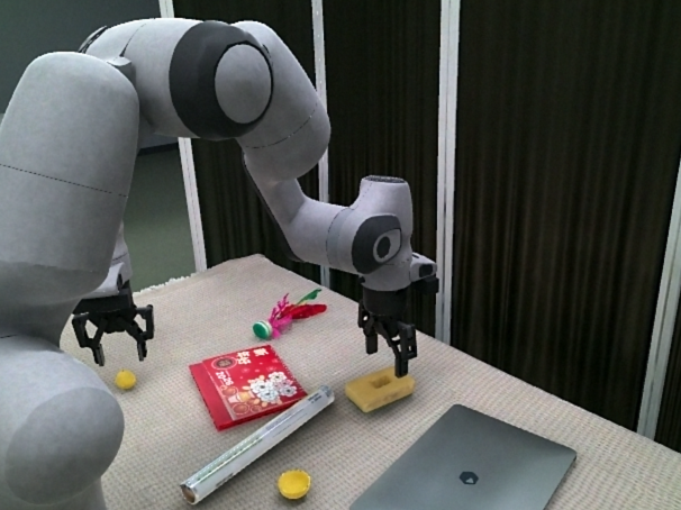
### Which one's nearer, the colourful shuttlecock at <290, 311> or the red desk calendar at <247, 393>? Answer in a sentence.
It's the red desk calendar.

### Compare the spot at <396, 485> with the spot at <459, 102>: which one is closer to the camera? Answer in a sentence.
That would be the spot at <396, 485>.

### Say the depth of the spot at <512, 226>. Tell me briefly.
About 54.4 inches.

### The colourful shuttlecock at <290, 311> from the red desk calendar at <247, 393>, distance? Tell me briefly.
Best guess: 12.0 inches.

### Say the depth of the spot at <187, 403>. Tell me briefly.
Roughly 42.5 inches.

### Need depth of the spot at <279, 138> from the camera. Tell me briefly.
Somewhere near 26.3 inches.

